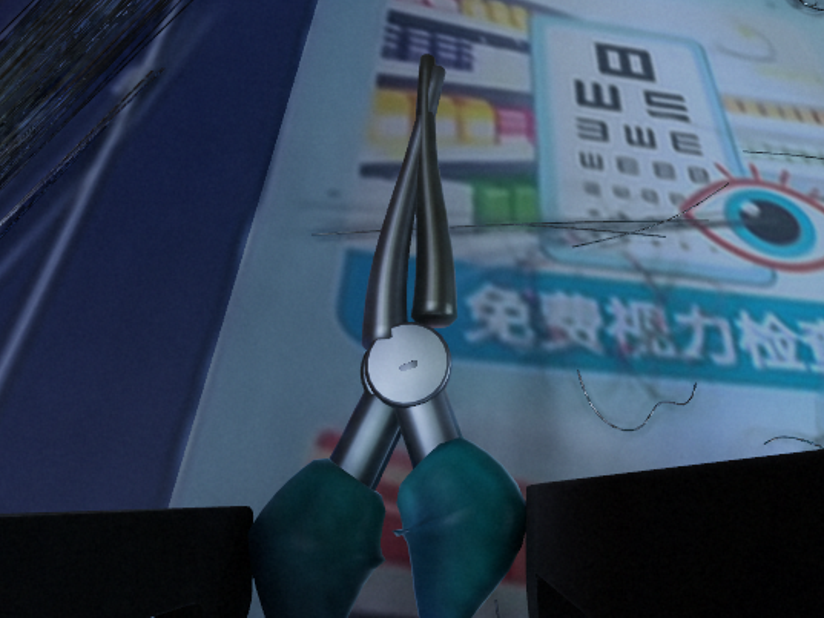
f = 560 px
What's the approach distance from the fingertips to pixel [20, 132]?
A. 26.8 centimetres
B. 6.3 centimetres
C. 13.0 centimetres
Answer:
C
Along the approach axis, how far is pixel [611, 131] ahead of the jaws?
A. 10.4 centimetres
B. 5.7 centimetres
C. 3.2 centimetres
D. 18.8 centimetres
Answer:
D
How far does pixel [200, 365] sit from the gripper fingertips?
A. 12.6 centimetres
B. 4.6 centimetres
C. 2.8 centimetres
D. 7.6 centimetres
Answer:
A
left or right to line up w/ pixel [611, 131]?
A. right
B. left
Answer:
A
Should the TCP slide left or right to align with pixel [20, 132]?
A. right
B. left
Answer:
B
